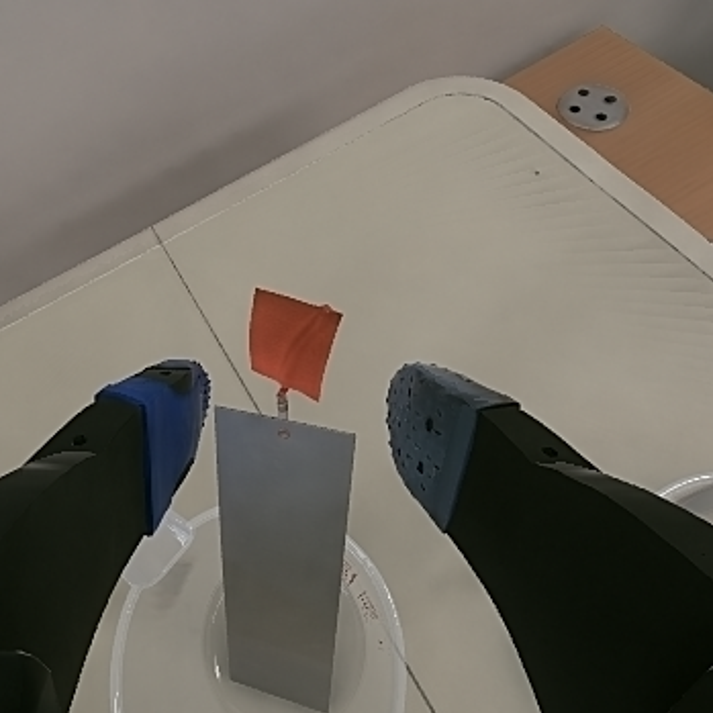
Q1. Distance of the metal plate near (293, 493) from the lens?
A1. ~17 cm

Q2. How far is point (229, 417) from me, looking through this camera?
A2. ~16 cm

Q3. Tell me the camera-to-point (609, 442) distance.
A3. ~29 cm

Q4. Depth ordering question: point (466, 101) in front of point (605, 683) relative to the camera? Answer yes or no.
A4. no

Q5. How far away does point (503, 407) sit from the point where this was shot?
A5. ~10 cm

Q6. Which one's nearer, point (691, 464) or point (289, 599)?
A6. point (289, 599)

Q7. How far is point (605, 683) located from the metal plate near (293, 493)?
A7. ~11 cm

